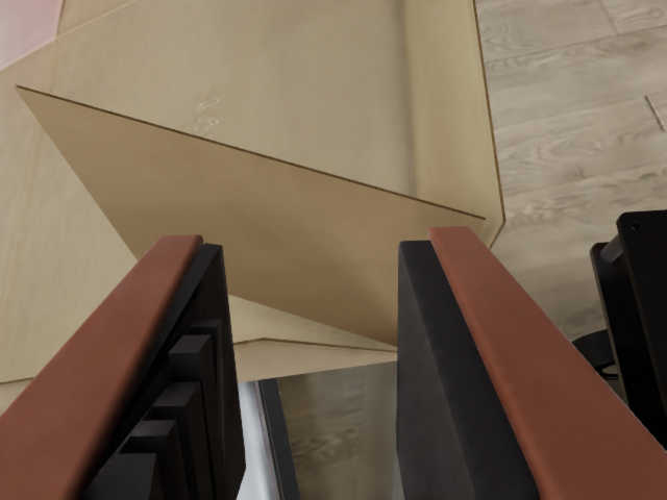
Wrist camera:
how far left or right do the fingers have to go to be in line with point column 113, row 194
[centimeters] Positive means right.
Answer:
-3.9
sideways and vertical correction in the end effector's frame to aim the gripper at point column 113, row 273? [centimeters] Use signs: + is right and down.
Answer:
[-6.9, 5.1]
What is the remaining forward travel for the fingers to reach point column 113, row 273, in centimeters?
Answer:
13.7
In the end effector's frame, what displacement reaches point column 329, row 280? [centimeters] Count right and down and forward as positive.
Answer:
[0.2, 1.7, 5.6]
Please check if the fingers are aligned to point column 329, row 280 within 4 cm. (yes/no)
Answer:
Yes.
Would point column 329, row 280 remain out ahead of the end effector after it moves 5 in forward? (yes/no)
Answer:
No.
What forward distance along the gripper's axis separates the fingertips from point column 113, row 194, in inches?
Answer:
2.3
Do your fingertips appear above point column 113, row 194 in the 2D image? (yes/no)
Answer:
No.
